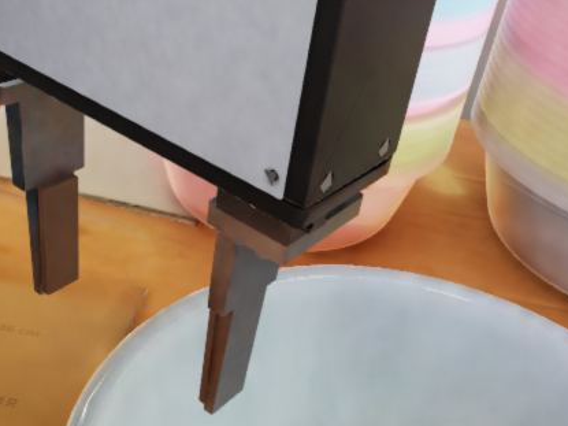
The range from the camera to pixel [404, 369] is 0.54 m.
Comparing pixel [368, 340] and pixel [405, 73], the more distant object is pixel [368, 340].
From the lens, pixel [415, 304] is about 0.53 m away.
Along the camera's viewing axis, pixel [504, 348] is 0.52 m out.
The vector from pixel [368, 340] to pixel [65, 15] has a length of 0.37 m.
Between pixel [65, 15] and pixel [91, 308], the one that lies farther from the camera is pixel [91, 308].
The direct distance between pixel [504, 348] and pixel [404, 369] works out to 0.07 m.
Measured point to point, pixel [91, 308] and pixel [415, 304] are 0.29 m apart.
